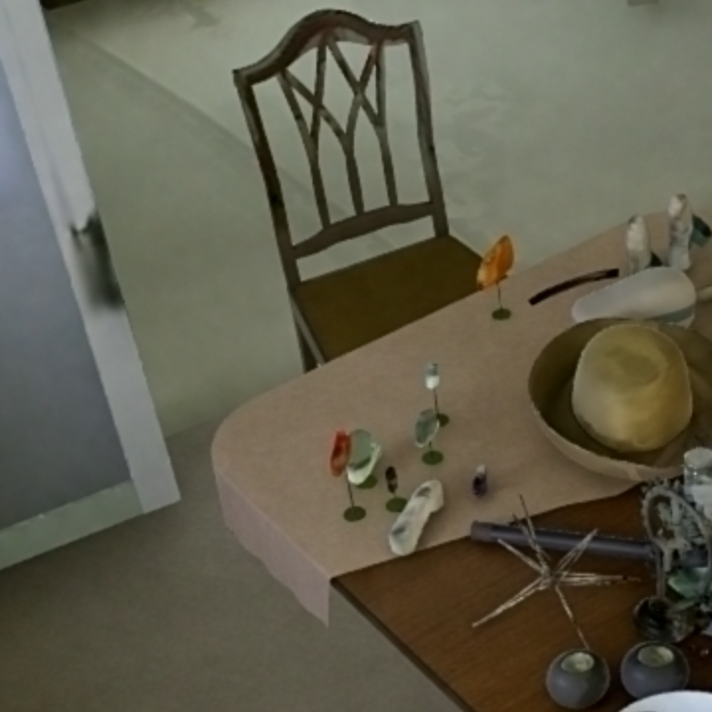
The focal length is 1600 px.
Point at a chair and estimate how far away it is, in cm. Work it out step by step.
Location: (335, 297)
Edge pixels: (269, 201), (437, 161)
Size in the image = √((437 − 269)² + (201 − 161)²) = 173 px
Real size ≈ 37.1 cm
Depth = focal length × real size / size in the image = 1600 × 37.1 / 173 = 343.1 cm
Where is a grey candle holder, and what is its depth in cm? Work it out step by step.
Location: (657, 669)
Edge pixels: (621, 675), (686, 662)
Size in the image = √((686 − 621)² + (675 − 662)²) = 66 px
Real size ≈ 7.8 cm
Depth = focal length × real size / size in the image = 1600 × 7.8 / 66 = 189.1 cm
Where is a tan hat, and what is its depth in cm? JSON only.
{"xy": [612, 390], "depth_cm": 217.6}
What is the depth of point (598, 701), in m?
1.911
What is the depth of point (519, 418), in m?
2.356
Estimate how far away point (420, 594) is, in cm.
208.6
